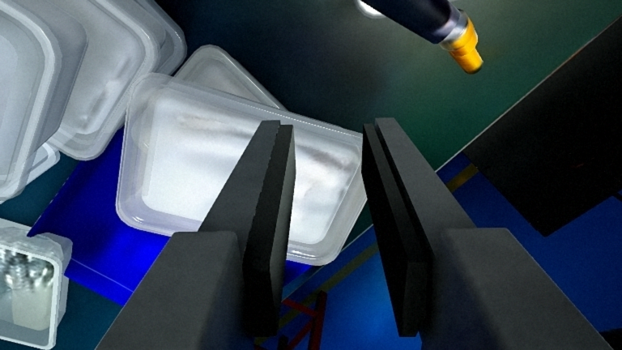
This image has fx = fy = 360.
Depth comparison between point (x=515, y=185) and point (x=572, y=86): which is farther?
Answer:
point (x=515, y=185)
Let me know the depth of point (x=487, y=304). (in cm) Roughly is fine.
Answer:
approx. 3 centimetres
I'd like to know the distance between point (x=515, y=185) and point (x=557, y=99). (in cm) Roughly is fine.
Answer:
approx. 20 centimetres
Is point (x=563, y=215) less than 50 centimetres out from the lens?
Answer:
no
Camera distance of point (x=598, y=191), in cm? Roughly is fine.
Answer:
approx. 82 centimetres
